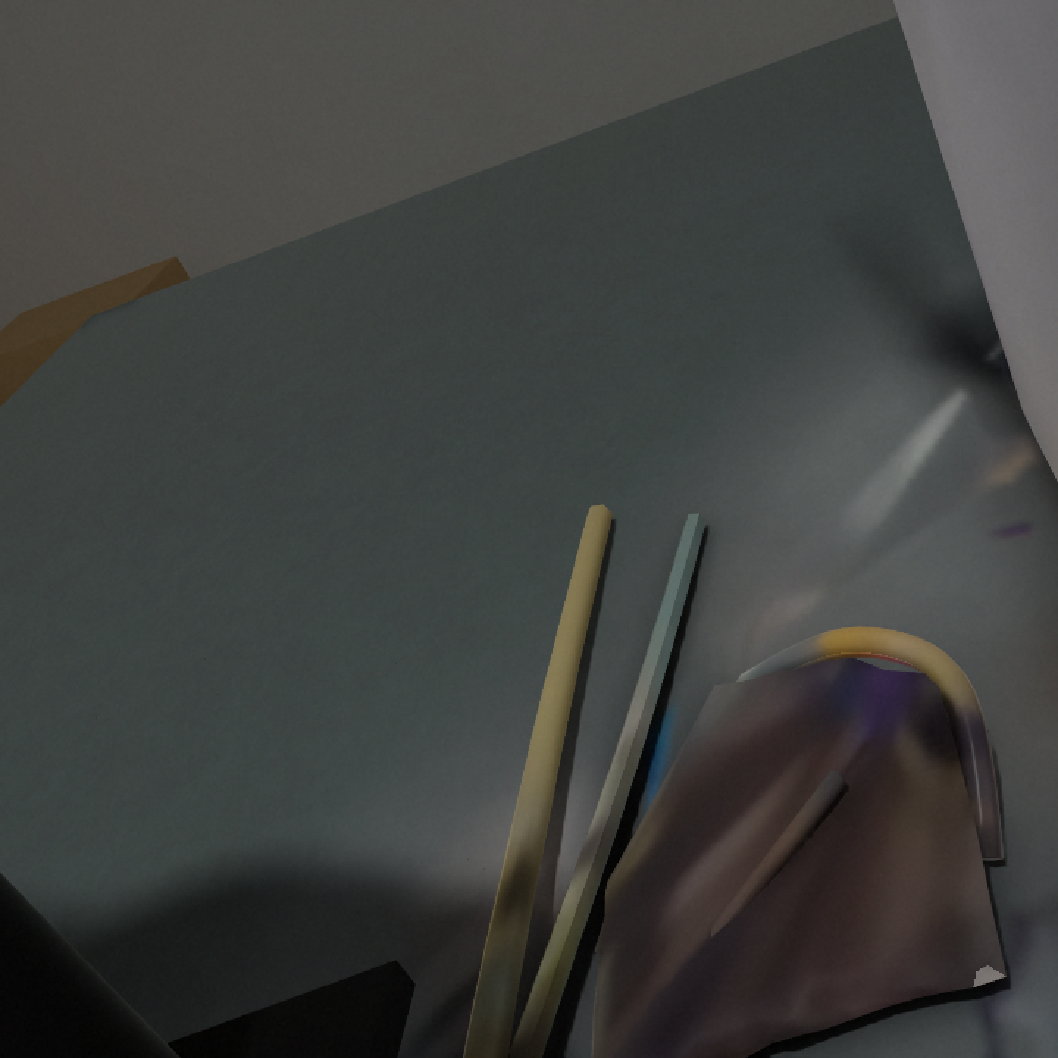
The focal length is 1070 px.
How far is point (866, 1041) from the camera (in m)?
0.27
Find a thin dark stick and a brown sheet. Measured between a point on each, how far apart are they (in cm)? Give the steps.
Thin dark stick: at (826, 795), depth ≈ 29.9 cm
Brown sheet: at (901, 804), depth ≈ 29.3 cm
Offset across the image ≈ 1.9 cm
Depth offset = 29.9 − 29.3 = 0.6 cm
Straight-line distance = √(offset across the image² + depth offset²) = √(1.9² + 0.6²) = 2.0 cm
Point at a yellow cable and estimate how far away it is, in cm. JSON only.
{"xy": [491, 1030], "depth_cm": 28.3}
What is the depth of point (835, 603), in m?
0.40
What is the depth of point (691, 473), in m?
0.51
